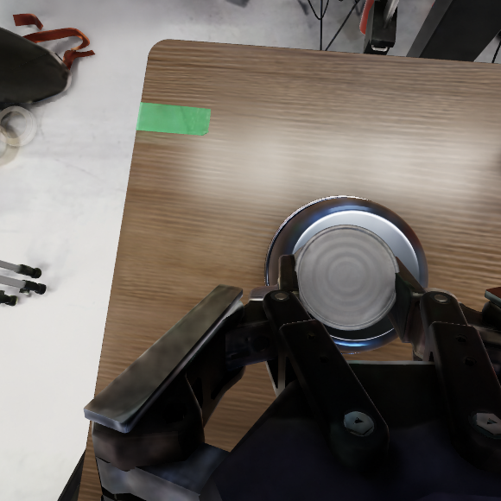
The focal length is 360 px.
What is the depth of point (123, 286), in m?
0.285
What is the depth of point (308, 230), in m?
0.230
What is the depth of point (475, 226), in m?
0.270
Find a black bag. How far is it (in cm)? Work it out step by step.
Pixel: (16, 67)
Opposite edges: (15, 102), (20, 35)
Size in the image = sqrt((20 - 15)^2 + (102 - 35)^2) = 67 px
Physical size ≈ 18.0 cm
Distance = focal length * physical size / size in the image = 360 * 18.0 / 67 = 96.7 cm
